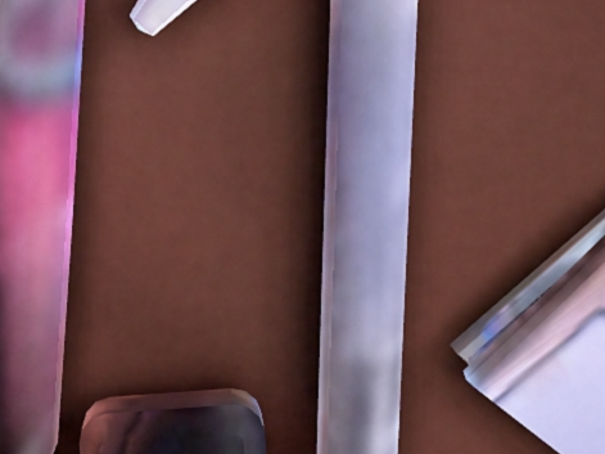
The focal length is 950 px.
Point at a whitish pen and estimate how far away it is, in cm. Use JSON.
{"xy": [366, 297], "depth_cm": 12.3}
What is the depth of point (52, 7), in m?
0.118
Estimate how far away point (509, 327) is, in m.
0.129
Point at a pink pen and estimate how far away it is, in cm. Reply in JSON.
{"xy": [43, 158], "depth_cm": 12.1}
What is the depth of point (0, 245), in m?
0.123
